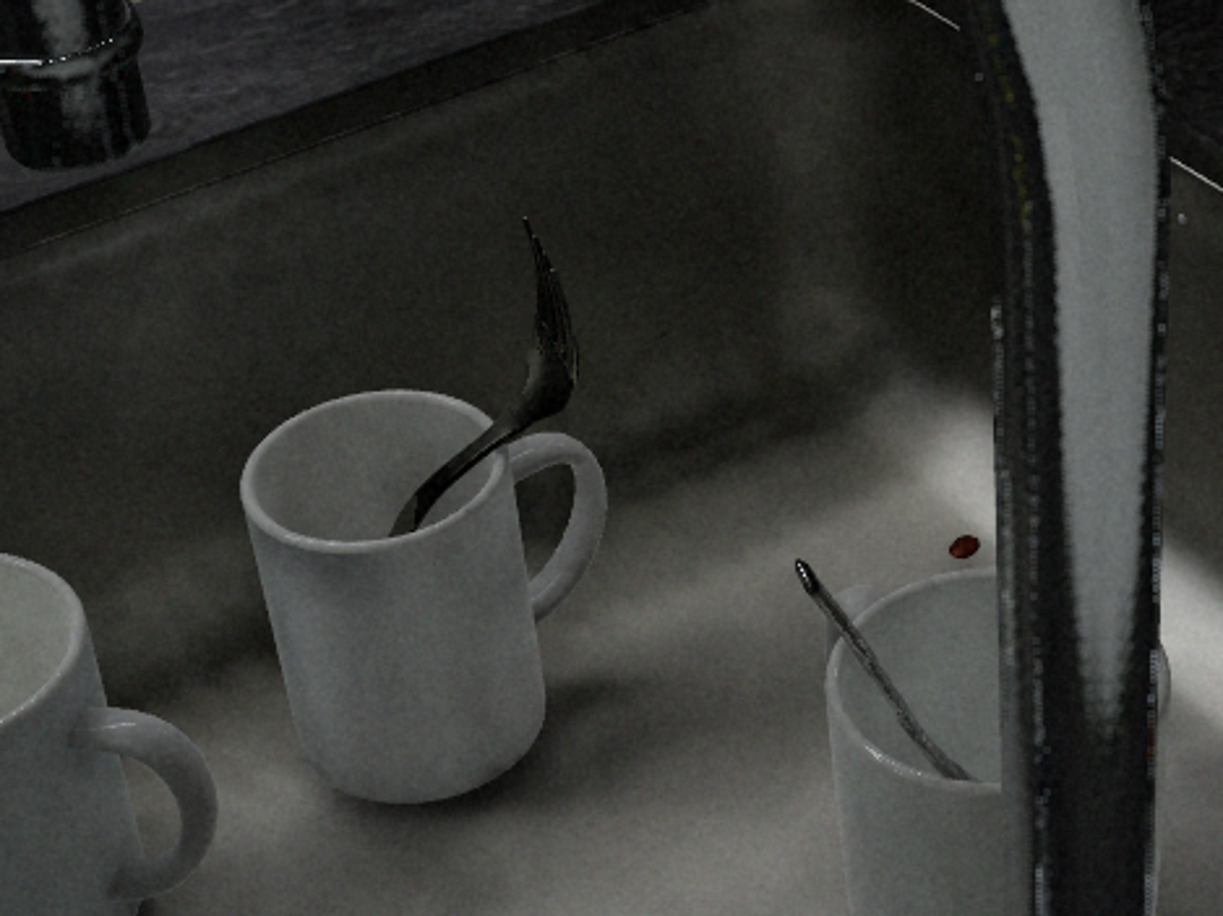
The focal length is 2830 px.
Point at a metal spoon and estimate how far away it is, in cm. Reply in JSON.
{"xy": [846, 622], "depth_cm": 56.1}
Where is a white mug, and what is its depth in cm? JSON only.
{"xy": [415, 635], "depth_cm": 71.3}
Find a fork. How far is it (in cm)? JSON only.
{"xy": [556, 327], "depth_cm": 70.2}
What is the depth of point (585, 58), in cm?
79.8
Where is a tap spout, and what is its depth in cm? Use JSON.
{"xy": [1065, 110], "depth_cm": 26.4}
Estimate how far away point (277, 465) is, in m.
0.735
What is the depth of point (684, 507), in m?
0.846
